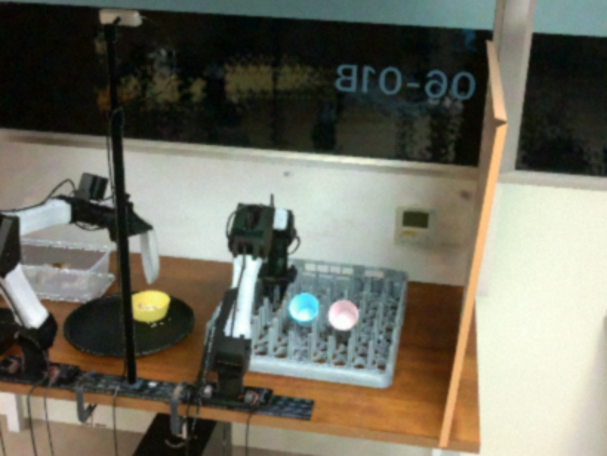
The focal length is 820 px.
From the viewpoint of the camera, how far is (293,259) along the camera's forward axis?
2531 millimetres

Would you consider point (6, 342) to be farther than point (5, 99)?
No

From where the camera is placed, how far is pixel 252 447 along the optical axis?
3012mm

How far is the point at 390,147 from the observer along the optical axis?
8.325 ft

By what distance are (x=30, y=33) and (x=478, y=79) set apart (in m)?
1.408

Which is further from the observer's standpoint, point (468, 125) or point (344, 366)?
point (468, 125)

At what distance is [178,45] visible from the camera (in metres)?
2.533

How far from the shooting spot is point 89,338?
2259mm

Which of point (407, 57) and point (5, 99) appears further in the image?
point (5, 99)

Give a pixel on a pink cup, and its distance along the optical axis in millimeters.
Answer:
(339, 320), 2206 millimeters

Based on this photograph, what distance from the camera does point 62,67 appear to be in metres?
2.629

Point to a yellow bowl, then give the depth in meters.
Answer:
[160,299], 2.418 meters

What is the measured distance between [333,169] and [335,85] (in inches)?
10.21

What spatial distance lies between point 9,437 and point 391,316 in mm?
1568

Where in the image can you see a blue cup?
(308, 304)

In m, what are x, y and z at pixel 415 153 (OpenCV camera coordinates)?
(0.346, -0.232, 2.530)

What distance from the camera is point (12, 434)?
10.020 feet

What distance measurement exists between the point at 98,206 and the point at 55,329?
12.88 inches

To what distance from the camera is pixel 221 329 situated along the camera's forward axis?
192.7 centimetres

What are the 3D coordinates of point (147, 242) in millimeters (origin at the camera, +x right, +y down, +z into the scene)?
(-448, 40, 2362)
